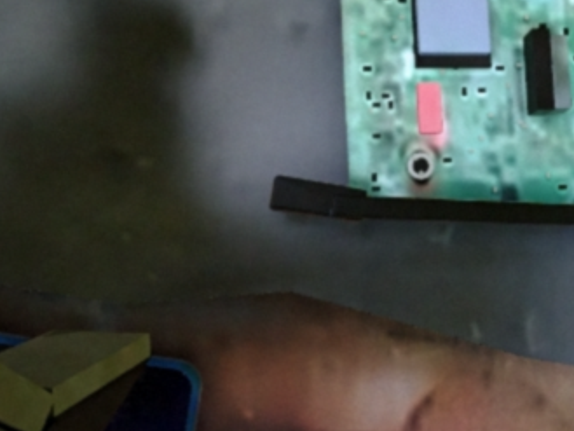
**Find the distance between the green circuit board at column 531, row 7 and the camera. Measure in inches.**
About 7.2in.

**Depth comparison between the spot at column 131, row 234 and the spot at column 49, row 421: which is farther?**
It's the spot at column 131, row 234.

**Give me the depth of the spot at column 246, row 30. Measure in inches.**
About 8.3in.

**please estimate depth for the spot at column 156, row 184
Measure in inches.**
That's 8.4in.

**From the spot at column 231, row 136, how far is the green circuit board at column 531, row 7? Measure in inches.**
It's about 4.5in.

